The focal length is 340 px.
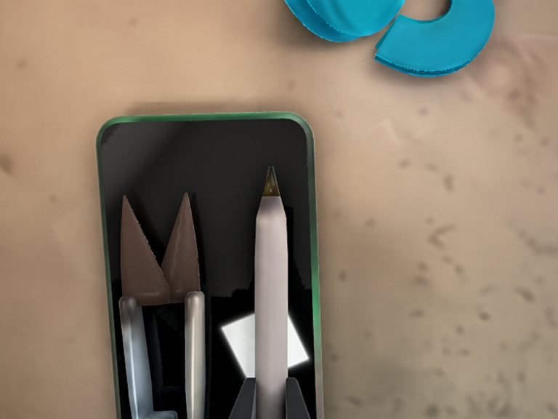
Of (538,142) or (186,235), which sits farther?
(538,142)

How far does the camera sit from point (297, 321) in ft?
0.408

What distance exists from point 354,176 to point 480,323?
0.261 feet

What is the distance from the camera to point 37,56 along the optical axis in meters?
0.140

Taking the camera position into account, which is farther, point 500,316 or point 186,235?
point 500,316

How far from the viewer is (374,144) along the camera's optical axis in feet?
0.459

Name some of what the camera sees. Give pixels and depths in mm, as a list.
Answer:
- white pen (274, 264): 104 mm
- scissors (174, 278): 118 mm

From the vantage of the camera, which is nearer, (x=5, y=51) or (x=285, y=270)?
(x=285, y=270)

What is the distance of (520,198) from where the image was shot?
13.9 cm

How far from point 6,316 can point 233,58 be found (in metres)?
0.141

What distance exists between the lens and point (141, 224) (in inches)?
4.81

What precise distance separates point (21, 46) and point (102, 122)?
0.152ft

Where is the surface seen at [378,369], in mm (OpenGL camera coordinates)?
(41, -66, -138)

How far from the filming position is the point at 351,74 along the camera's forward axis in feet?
0.460

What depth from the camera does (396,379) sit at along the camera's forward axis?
0.454 ft

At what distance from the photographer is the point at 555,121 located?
0.140 m

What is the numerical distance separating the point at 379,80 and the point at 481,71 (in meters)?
0.042

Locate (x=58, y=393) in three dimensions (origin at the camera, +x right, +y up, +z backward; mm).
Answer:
(-90, -75, -138)
